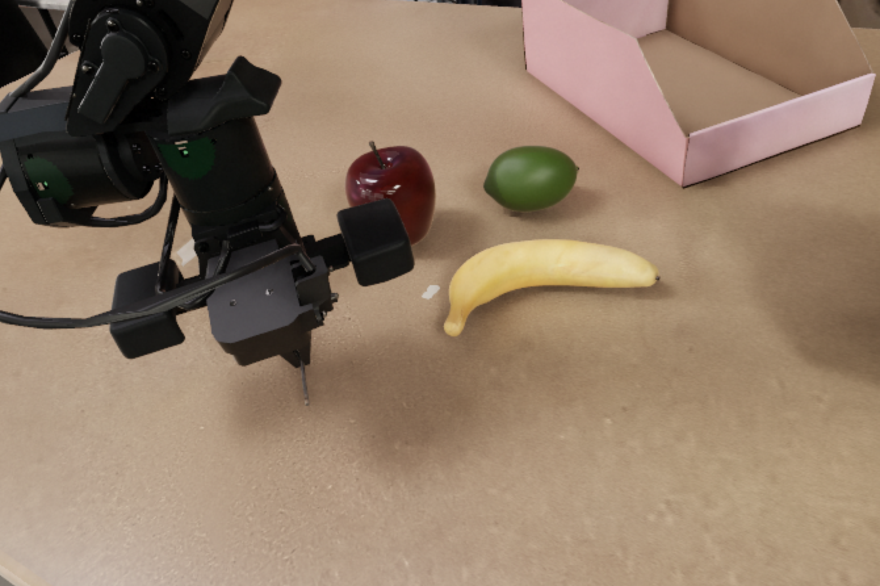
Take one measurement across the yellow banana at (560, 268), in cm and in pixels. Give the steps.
Real span ≈ 13.8 cm
Edge pixels: (449, 297), (630, 251)
Span in pixels = √((630 - 449)² + (297 - 251)²) = 187 px
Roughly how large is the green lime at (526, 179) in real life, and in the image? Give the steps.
Real span ≈ 7.9 cm
Edge pixels: (484, 179), (576, 179)
Span in pixels = 576 - 484 = 92 px
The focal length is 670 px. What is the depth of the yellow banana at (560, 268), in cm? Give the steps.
Distance = focal length × real span / span in pixels = 670 × 13.8 / 187 = 49.4 cm
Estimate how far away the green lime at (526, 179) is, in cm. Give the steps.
Distance = focal length × real span / span in pixels = 670 × 7.9 / 92 = 57.5 cm
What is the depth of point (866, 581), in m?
0.331
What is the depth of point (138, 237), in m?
0.647
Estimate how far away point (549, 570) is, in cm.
35.4
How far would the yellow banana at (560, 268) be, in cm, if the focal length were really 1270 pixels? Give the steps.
Distance = focal length × real span / span in pixels = 1270 × 13.8 / 187 = 93.7 cm
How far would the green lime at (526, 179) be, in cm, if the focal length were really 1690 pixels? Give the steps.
Distance = focal length × real span / span in pixels = 1690 × 7.9 / 92 = 145.1 cm
